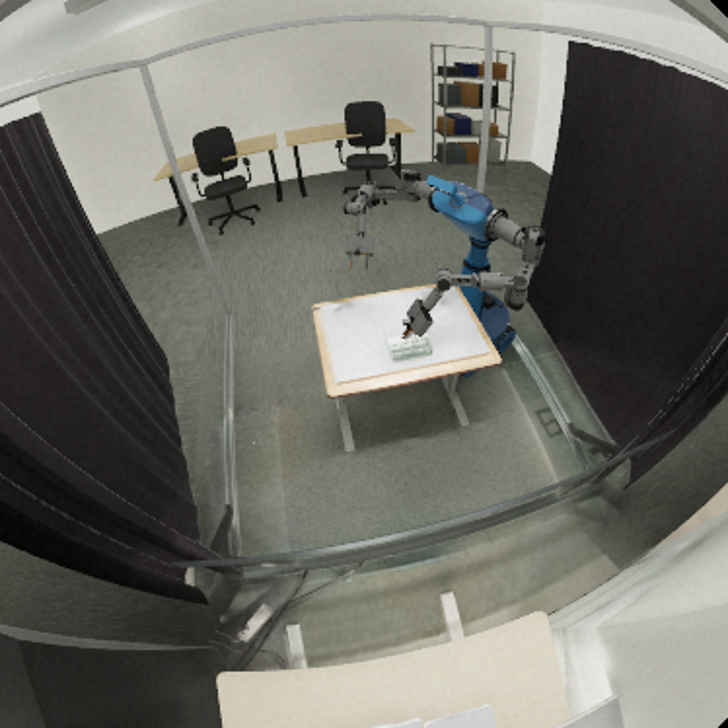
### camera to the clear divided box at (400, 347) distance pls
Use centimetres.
157 centimetres

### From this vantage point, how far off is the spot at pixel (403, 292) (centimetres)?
188 centimetres

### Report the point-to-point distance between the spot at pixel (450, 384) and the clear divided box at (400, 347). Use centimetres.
69 centimetres

